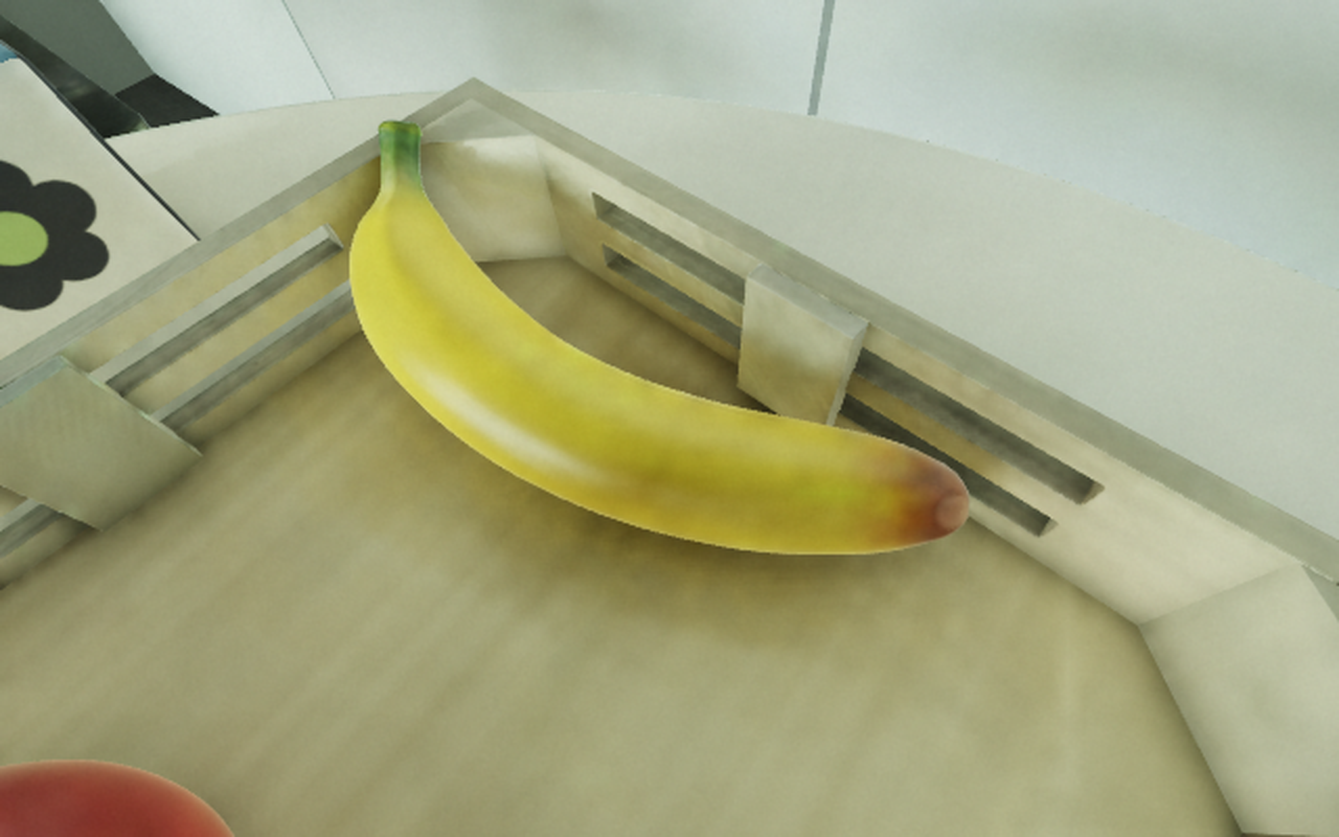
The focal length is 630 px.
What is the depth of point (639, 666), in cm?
15.4
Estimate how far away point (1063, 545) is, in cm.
15.2
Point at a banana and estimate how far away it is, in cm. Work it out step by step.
Position in the image: (574, 425)
Edge pixels: (358, 230), (859, 554)
Apparent span = sqrt((859 - 358)^2 + (554 - 230)^2) = 597 px
Real span: about 15.1 cm
Distance from the camera = focal length * real span / apparent span = 630 * 15.1 / 597 = 15.9 cm
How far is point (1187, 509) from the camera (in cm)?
12.1
